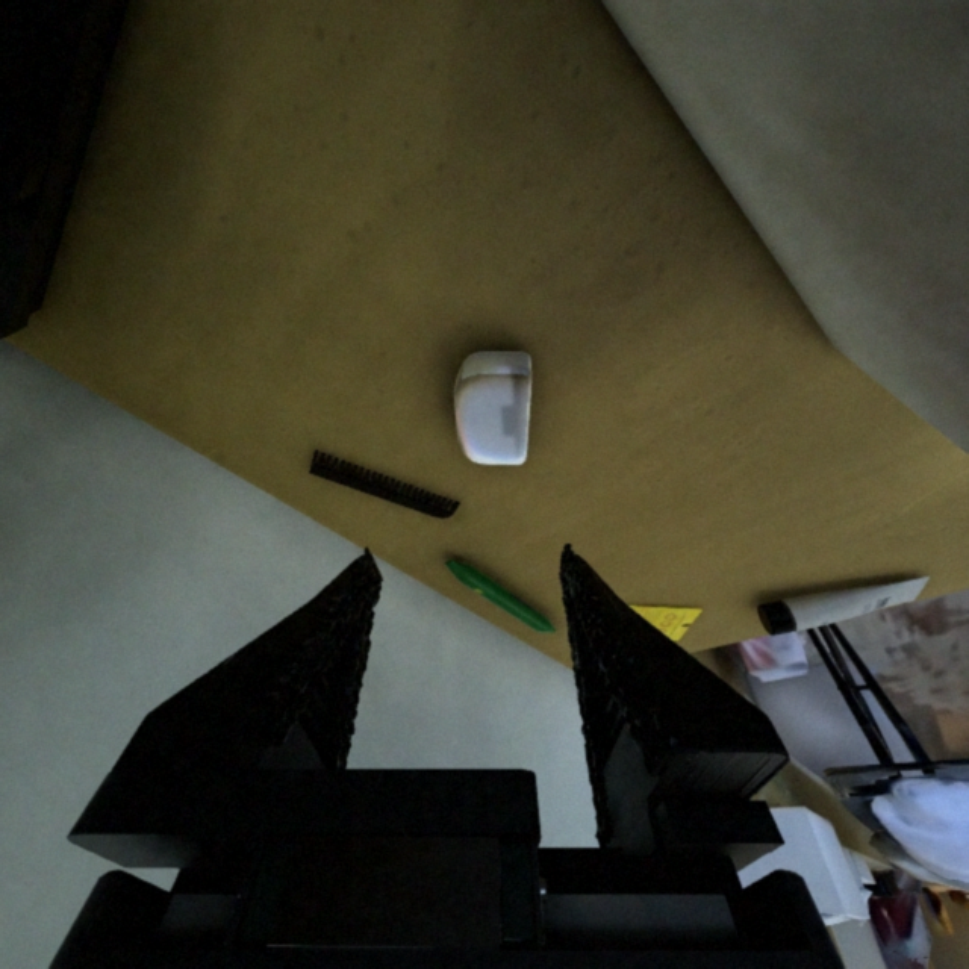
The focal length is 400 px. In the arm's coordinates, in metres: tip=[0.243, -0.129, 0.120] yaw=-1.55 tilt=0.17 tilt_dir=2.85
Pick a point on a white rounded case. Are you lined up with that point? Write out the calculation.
White rounded case: at (480, 389)
Going straight down, the gripper lands at: (483, 424)
Offset right in the image ≈ -0.001 m
Offset up in the image ≈ 0.020 m
Image right, in the arm's axes = (cos(yaw), sin(yaw)) = (cos(-1.55), sin(-1.55)) = (0.021, -1.000)
Image up, in the arm's axes = (-sin(yaw), cos(yaw)) = (1.000, 0.021)
Move = offset right × image right + offset up × image up = -0.001 × (0.021, -1.000) + 0.020 × (1.000, 0.021) = (0.020, 0.001) m
Target = tip + move = (0.243, -0.129) + (0.020, 0.001) = (0.263, -0.128) m
Length of the move = √(0.020² + 0.001²) = 0.02002 m
Lined up (within 0.02 m)? 0.02002 ≥ 0.02, so no
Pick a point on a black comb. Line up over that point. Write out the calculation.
Black comb: at (338, 474)
Going straight down, the gripper lands at: (483, 424)
Offset right in the image ≈ -0.097 m
Offset up in the image ≈ -0.061 m
Image right, in the arm's axes = (cos(yaw), sin(yaw)) = (cos(-1.55), sin(-1.55)) = (0.021, -1.000)
Image up, in the arm's axes = (-sin(yaw), cos(yaw)) = (1.000, 0.021)
Move = offset right × image right + offset up × image up = -0.097 × (0.021, -1.000) + (-0.061) × (1.000, 0.021) = (-0.063, 0.096) m
Target = tip + move = (0.243, -0.129) + (-0.063, 0.096) = (0.180, -0.033) m
Length of the move = √((-0.063)² + 0.096²) = 0.115 m
Lined up before the move (within 0.02 m)? 0.115 ≥ 0.02, so no
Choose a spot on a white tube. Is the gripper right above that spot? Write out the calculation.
White tube: at (862, 601)
Going straight down, the gripper lands at: (483, 424)
Offset right in the image ≈ 0.300 m
Offset up in the image ≈ -0.170 m
Image right, in the arm's axes = (cos(yaw), sin(yaw)) = (cos(-1.55), sin(-1.55)) = (0.021, -1.000)
Image up, in the arm's axes = (-sin(yaw), cos(yaw)) = (1.000, 0.021)
Move = offset right × image right + offset up × image up = 0.300 × (0.021, -1.000) + (-0.170) × (1.000, 0.021) = (-0.164, -0.304) m
Target = tip + move = (0.243, -0.129) + (-0.164, -0.304) = (0.079, -0.433) m
Length of the move = √((-0.164)² + (-0.304)²) = 0.345 m
Lined up (within 0.02 m)? 0.345 ≥ 0.02, so no
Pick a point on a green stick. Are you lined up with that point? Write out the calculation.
Green stick: at (467, 571)
Going straight down, the gripper lands at: (483, 424)
Offset right in the image ≈ -0.014 m
Offset up in the image ≈ -0.158 m
Image right, in the arm's axes = (cos(yaw), sin(yaw)) = (cos(-1.55), sin(-1.55)) = (0.021, -1.000)
Image up, in the arm's axes = (-sin(yaw), cos(yaw)) = (1.000, 0.021)
Move = offset right × image right + offset up × image up = -0.014 × (0.021, -1.000) + (-0.158) × (1.000, 0.021) = (-0.158, 0.011) m
Target = tip + move = (0.243, -0.129) + (-0.158, 0.011) = (0.085, -0.118) m
Length of the move = √((-0.158)² + 0.011²) = 0.158 m
Lined up (within 0.02 m)? 0.158 ≥ 0.02, so no
